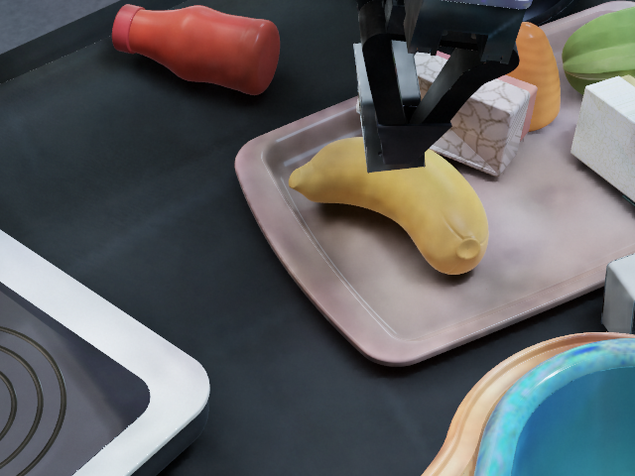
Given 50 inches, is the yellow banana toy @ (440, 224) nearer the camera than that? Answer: yes
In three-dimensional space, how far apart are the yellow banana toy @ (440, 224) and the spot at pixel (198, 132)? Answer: 5.8 inches
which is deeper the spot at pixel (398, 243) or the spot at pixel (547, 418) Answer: the spot at pixel (398, 243)
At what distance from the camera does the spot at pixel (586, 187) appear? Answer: 30.7 inches
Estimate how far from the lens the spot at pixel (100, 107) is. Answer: 33.1 inches
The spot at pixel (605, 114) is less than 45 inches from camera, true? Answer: yes
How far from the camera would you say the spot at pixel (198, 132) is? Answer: 32.4 inches
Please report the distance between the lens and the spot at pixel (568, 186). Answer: 30.7 inches
